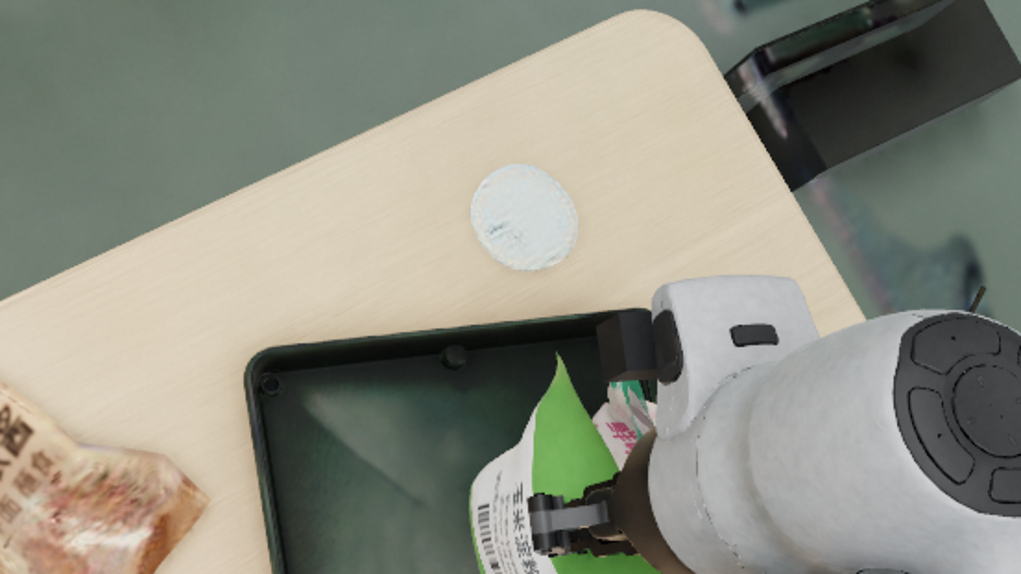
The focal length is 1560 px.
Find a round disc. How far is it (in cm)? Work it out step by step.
Pixel: (510, 207)
Endpoints: (483, 179), (562, 258)
Size in pixels = sqrt((562 - 483)^2 + (258 - 179)^2) = 112 px
Actual size: about 7.6 cm
Depth = focal length * actual size / size in pixels = 1560 * 7.6 / 112 = 105.9 cm
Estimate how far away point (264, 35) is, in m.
1.797
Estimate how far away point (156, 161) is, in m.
1.714
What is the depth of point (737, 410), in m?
0.587
